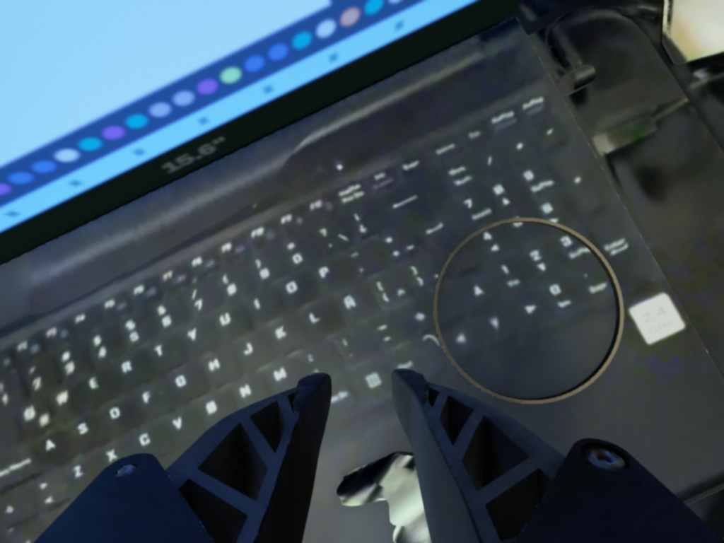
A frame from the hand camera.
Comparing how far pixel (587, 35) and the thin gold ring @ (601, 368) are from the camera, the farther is pixel (587, 35).
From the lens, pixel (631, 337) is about 6.7 inches away.
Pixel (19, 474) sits 7.2 inches from the camera.
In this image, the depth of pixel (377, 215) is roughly 7.2 inches.
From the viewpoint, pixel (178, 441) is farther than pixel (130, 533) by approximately 5.4 inches.
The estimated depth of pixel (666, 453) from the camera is 6.5 inches.
